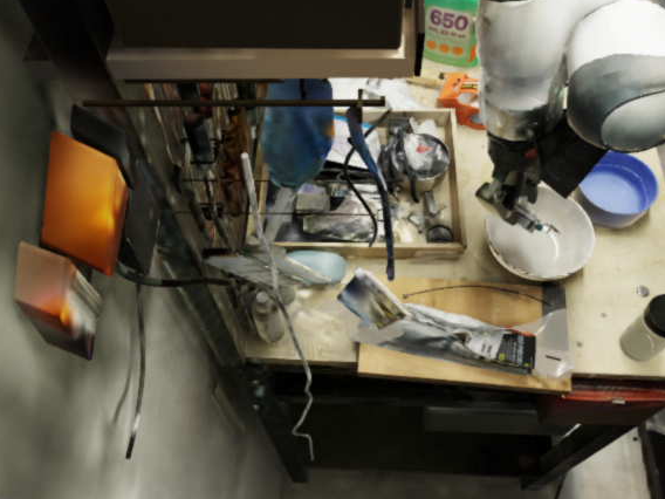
Q1. Determine whether the plastic package at 496,342 is positioned at a distance of less than 70 in from the camera. Yes or no?
A1. yes

Q2. What's the difference between how far the surface at 408,438 is and how far the surface at 80,333 is from the camera? No need to be exact.
A2. approx. 44 in

Q3. Which is the more faraway one, the surface at 172,273 or the surface at 297,302?
A3. the surface at 297,302

Q4. I need to know which is nearer the camera, the surface at 231,104 or the surface at 390,446.
A4. the surface at 231,104

Q5. I need the actual distance from the surface at 172,273 to the surface at 80,333, not the on-screen one. No need to be exact.
A5. approx. 9 in

Q6. Need depth of the surface at 419,313 from the camera. No need to be exact.
A6. approx. 32 in

